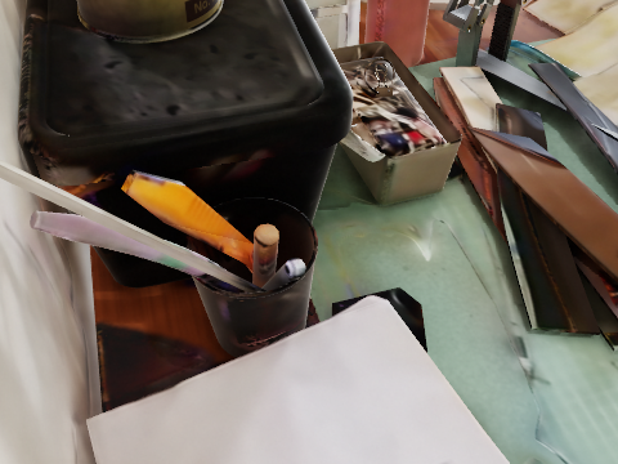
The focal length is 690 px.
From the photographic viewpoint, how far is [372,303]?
0.461 m

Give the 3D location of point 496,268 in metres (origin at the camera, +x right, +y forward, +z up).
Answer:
(0.151, 0.556, -0.030)

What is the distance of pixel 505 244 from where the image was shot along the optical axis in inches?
22.61

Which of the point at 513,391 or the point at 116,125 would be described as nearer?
the point at 116,125

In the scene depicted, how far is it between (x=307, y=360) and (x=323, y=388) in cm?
2.2

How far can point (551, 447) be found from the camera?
45.0cm

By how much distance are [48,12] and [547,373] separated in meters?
0.459

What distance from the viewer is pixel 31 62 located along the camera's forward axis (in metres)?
0.473

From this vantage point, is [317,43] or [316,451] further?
[317,43]

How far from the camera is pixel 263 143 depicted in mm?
445

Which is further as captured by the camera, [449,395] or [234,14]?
[234,14]

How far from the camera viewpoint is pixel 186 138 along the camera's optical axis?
0.428 metres

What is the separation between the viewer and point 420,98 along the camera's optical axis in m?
0.630

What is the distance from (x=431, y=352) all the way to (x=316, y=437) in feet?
0.435

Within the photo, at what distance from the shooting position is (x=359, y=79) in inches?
25.17

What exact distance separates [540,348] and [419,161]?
0.574 ft

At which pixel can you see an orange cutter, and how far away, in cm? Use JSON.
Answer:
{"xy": [152, 193], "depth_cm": 41.2}

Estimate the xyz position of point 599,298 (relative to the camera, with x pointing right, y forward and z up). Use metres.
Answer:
(0.222, 0.529, -0.051)
